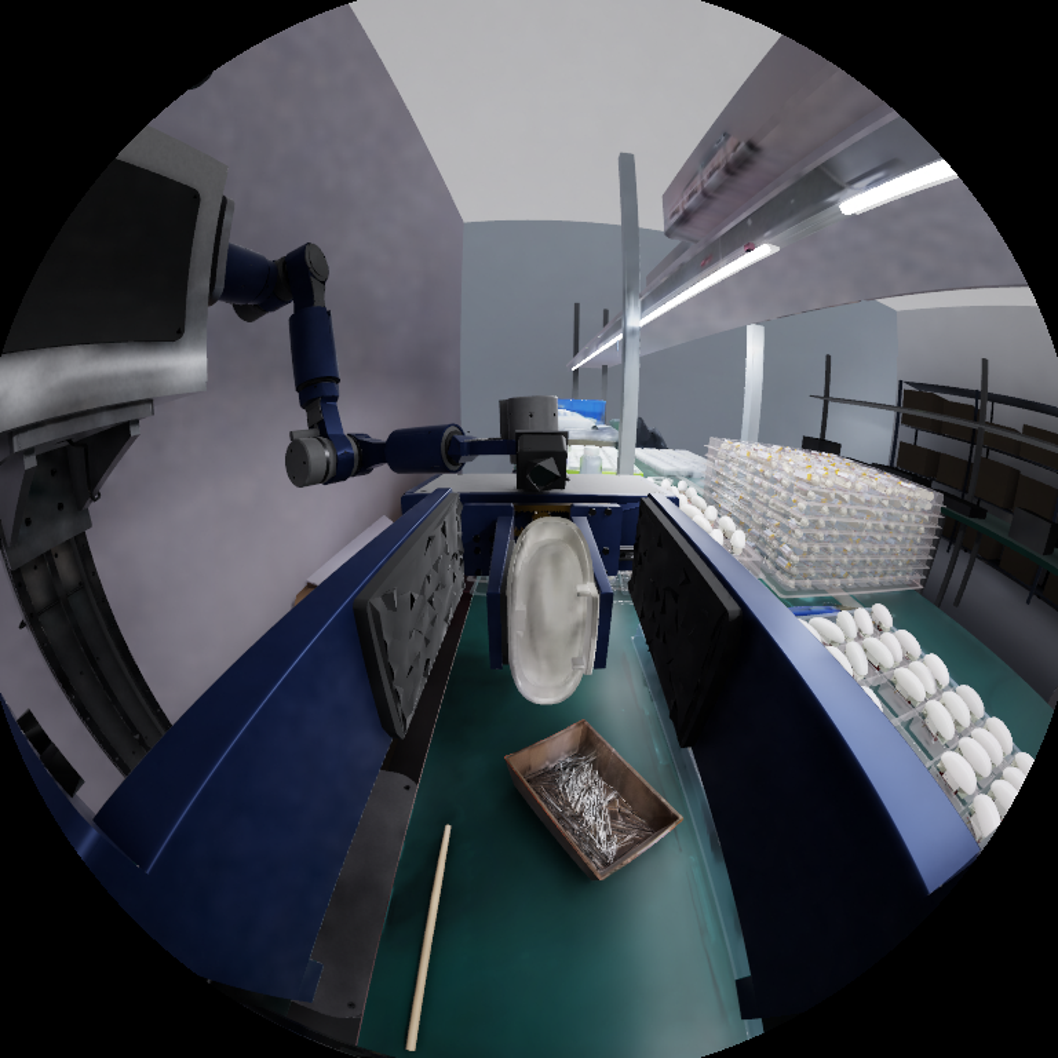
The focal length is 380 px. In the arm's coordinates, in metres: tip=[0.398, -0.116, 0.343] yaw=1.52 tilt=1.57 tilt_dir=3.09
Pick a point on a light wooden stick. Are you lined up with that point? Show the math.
Light wooden stick: pixel (442, 856)
Where the gripper would land if it went straight down: (531, 888)
Error right in the picture ≈ -0.064 m
Error up in the picture ≈ 0.019 m
Picture right, in the arm's axes = (cos(yaw), sin(yaw)) = (cos(1.52), sin(1.52)) = (0.051, 0.999)
Picture up, in the arm's axes = (-sin(yaw), cos(yaw)) = (-0.999, 0.051)
Move = error right × picture right + error up × picture up = -0.064 × (0.051, 0.999) + 0.019 × (-0.999, 0.051) = (-0.022, -0.063) m
Target = tip + move = (0.398, -0.116) + (-0.022, -0.063) = (0.376, -0.179) m
Length of the move = √((-0.022)² + (-0.063)²) = 0.067 m
Lined up (within 0.02 m)? 0.067 ≥ 0.02, so no
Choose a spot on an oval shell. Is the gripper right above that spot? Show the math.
Oval shell: pixel (561, 565)
Where the gripper would land if it went straight down: (531, 888)
Error right in the picture ≈ 0.004 m
Error up in the picture ≈ 0.019 m
Picture right, in the arm's axes = (cos(yaw), sin(yaw)) = (cos(1.52), sin(1.52)) = (0.051, 0.999)
Picture up, in the arm's axes = (-sin(yaw), cos(yaw)) = (-0.999, 0.051)
Move = error right × picture right + error up × picture up = 0.004 × (0.051, 0.999) + 0.019 × (-0.999, 0.051) = (-0.019, 0.005) m
Target = tip + move = (0.398, -0.116) + (-0.019, 0.005) = (0.379, -0.111) m
Length of the move = √((-0.019)² + 0.005²) = 0.01965 m
Lined up (within 0.02 m)? 0.01965 < 0.02, so yes
